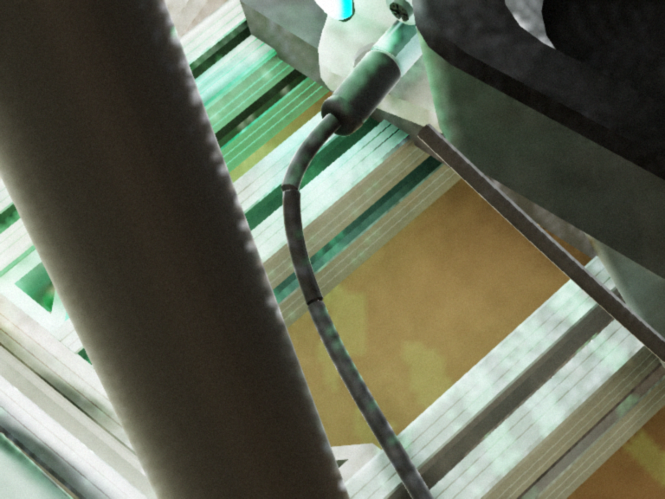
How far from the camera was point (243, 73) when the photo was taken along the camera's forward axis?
793 mm

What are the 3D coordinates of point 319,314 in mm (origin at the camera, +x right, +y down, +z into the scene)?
(-4, 21, 688)

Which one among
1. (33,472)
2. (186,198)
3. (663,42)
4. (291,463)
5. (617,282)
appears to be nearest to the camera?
(186,198)

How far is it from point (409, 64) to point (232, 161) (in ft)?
0.354

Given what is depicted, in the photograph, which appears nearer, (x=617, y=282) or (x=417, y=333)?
(x=617, y=282)

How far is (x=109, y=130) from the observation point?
1.066 ft

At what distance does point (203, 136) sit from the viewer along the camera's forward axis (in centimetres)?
34.4

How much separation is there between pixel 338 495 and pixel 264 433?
3.7cm

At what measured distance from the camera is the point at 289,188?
2.302 ft

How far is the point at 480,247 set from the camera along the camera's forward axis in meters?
0.762

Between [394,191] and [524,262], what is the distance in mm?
56

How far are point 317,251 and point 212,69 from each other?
0.307 feet

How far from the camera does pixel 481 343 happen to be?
2.404 ft

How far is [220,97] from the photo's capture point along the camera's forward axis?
78.8cm

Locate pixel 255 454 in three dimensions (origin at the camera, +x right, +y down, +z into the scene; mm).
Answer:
(-14, 37, 388)

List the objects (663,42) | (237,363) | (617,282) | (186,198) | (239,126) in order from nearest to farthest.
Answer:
(186,198), (237,363), (663,42), (617,282), (239,126)

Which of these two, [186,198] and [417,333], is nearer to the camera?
[186,198]

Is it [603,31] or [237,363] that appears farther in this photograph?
[603,31]

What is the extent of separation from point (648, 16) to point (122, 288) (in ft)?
0.716

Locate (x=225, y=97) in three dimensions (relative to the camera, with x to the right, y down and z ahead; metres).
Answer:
(-0.039, -0.056, 0.790)

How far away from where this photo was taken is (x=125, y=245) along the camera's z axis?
34.3 centimetres

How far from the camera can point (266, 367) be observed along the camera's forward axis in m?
0.379

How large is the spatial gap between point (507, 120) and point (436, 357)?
0.754ft
